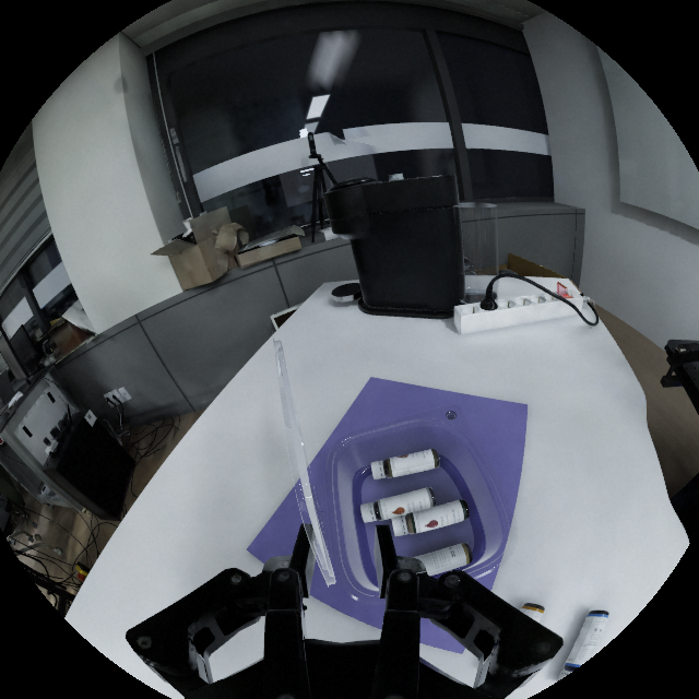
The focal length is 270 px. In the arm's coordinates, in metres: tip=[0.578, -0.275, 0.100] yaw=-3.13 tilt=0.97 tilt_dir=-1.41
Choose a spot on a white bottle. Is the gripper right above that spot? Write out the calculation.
White bottle: pixel (428, 520)
Where the gripper would land: (378, 572)
Offset right in the image ≈ 0.055 m
Offset up in the image ≈ 0.044 m
Image right, in the arm's axes = (cos(yaw), sin(yaw)) = (cos(-3.13), sin(-3.13)) = (-1.000, -0.012)
Image up, in the arm's axes = (-sin(yaw), cos(yaw)) = (0.012, -1.000)
Move = offset right × image right + offset up × image up = 0.055 × (-1.000, -0.012) + 0.044 × (0.012, -1.000) = (-0.054, -0.045) m
Target = tip + move = (0.578, -0.275) + (-0.054, -0.045) = (0.524, -0.320) m
Length of the move = √((-0.054)² + (-0.045)²) = 0.070 m
Lined up (within 0.02 m)? 0.070 ≥ 0.02, so no
